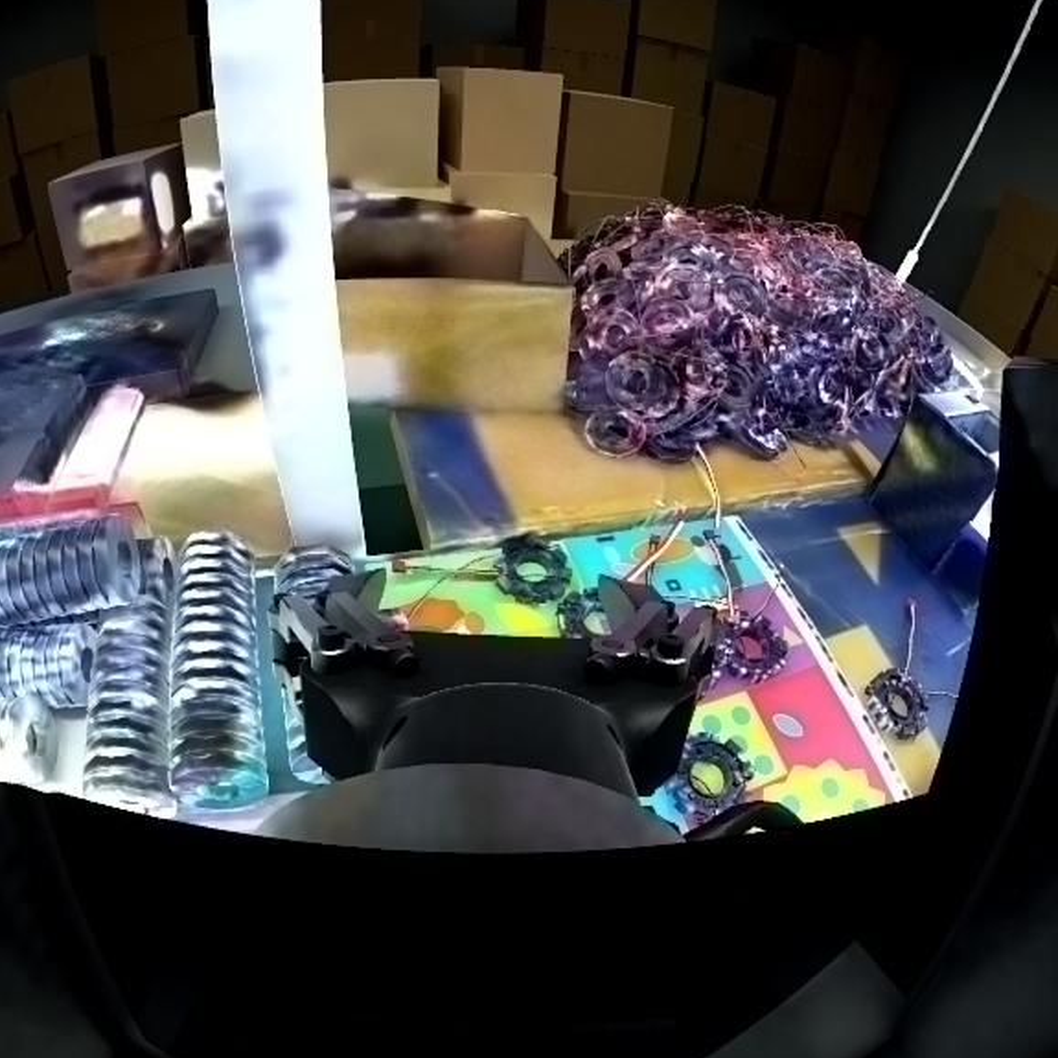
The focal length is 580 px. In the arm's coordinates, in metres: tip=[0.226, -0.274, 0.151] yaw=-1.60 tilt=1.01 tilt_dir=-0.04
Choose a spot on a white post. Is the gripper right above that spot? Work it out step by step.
White post: at (291, 346)
Spot straight below the gripper: (474, 740)
Gap right in the picture ≈ -0.127 m
Gap up in the picture ≈ 0.152 m
Picture right, in the arm's axes = (cos(yaw), sin(yaw)) = (cos(-1.60), sin(-1.60)) = (-0.029, -1.000)
Picture up, in the arm's axes = (-sin(yaw), cos(yaw)) = (1.000, -0.029)
Move = gap right * picture right + gap up * picture up = -0.127 * (-0.029, -1.000) + 0.152 * (1.000, -0.029) = (0.156, 0.123) m
Goal = tip + move = (0.226, -0.274) + (0.156, 0.123) = (0.382, -0.151) m
Distance to move = sqrt(0.156^2 + 0.123^2) = 0.199 m
Lined up (within 0.02 m)? 0.199 >= 0.02, so no
